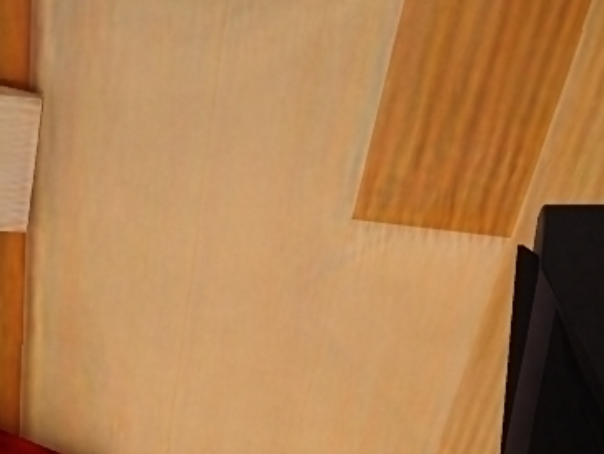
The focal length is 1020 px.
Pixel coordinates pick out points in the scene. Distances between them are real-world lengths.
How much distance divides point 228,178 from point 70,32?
1.55 inches

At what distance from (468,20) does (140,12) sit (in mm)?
55

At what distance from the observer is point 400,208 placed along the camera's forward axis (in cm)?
19.5

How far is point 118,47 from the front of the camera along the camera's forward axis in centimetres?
17.4

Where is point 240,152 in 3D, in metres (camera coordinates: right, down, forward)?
(-0.011, -0.014, 0.187)

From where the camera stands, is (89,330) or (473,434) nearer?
(89,330)

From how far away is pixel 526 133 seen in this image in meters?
0.187

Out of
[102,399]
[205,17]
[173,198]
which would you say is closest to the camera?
[205,17]

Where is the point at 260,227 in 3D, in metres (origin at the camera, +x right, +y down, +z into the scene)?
(-0.008, 0.000, 0.196)

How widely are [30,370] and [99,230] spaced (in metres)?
0.040

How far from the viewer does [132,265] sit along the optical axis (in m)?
0.200

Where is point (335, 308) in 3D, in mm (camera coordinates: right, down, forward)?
(7, 17, 208)

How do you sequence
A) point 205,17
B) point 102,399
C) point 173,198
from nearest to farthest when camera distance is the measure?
point 205,17
point 173,198
point 102,399

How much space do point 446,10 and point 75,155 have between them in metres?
0.071

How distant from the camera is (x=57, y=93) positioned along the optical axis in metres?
0.178

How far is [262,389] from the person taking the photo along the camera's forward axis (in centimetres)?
22.0

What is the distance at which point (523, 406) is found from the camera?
72 millimetres

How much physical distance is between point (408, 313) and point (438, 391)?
0.077ft

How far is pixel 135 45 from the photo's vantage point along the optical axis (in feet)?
0.570

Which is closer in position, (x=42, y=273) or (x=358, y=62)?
(x=358, y=62)

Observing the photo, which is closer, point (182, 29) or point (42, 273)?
point (182, 29)

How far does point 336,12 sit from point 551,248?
0.110 m

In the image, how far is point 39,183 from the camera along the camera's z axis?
0.189m
